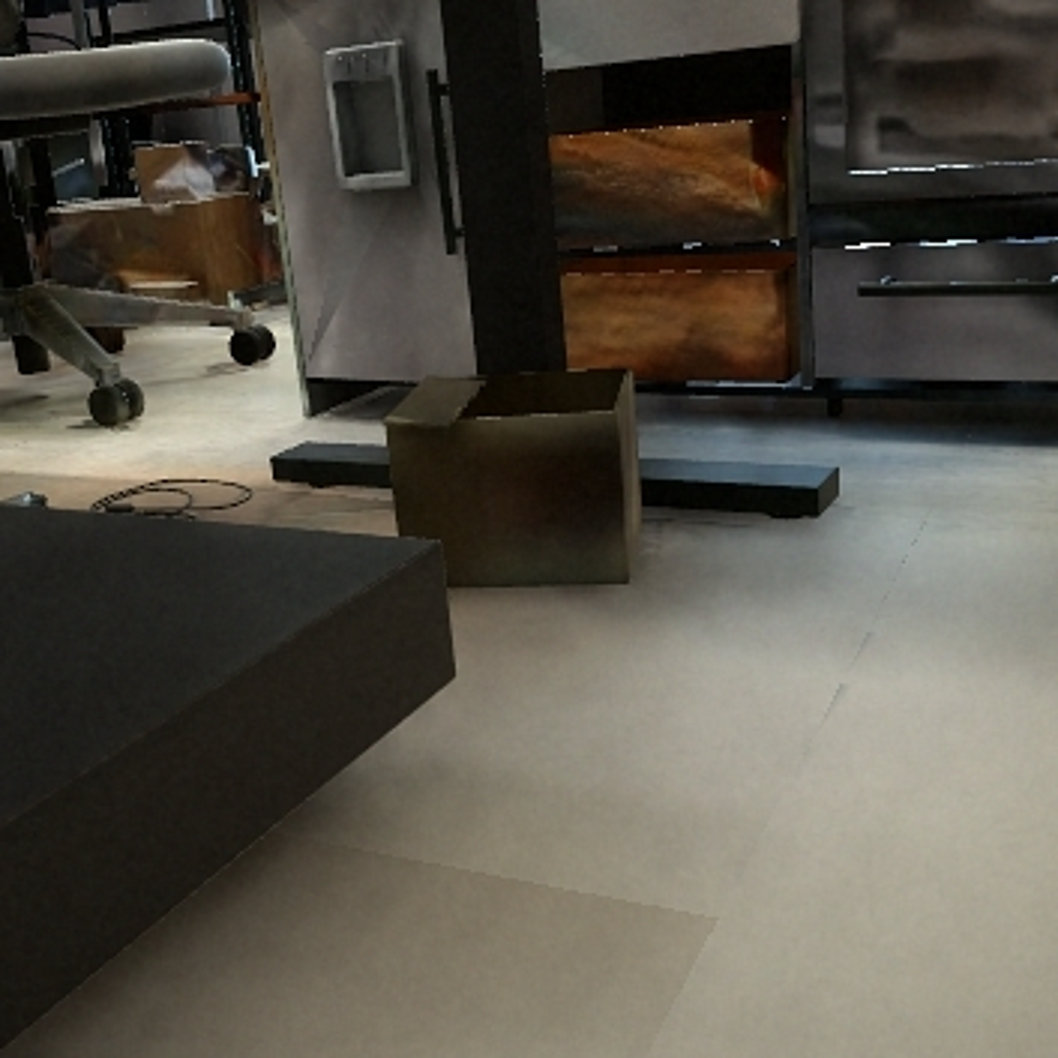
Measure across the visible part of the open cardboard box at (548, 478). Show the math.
Real size: about 21.2 cm
Edges: (393, 485), (637, 474)
Apparent size = sqrt((637 - 393)^2 + (485 - 474)^2) = 244 px
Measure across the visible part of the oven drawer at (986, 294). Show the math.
Real size: about 13.9 cm
Edges: (986, 240), (986, 379)
Apparent size = 379 - 240 = 139 px
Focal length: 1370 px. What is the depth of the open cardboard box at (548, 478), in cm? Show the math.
Distance = focal length * real size / apparent size = 1370 * 21.2 / 244 = 119.0 cm
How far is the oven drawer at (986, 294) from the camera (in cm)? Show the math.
Distance = focal length * real size / apparent size = 1370 * 13.9 / 139 = 137.0 cm
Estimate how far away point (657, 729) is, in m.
0.865
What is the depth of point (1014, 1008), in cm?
58.5
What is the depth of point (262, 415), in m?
1.881
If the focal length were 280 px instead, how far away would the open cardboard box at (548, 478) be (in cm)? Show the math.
Distance = focal length * real size / apparent size = 280 * 21.2 / 244 = 24.3 cm
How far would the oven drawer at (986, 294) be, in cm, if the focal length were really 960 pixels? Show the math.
Distance = focal length * real size / apparent size = 960 * 13.9 / 139 = 96.0 cm
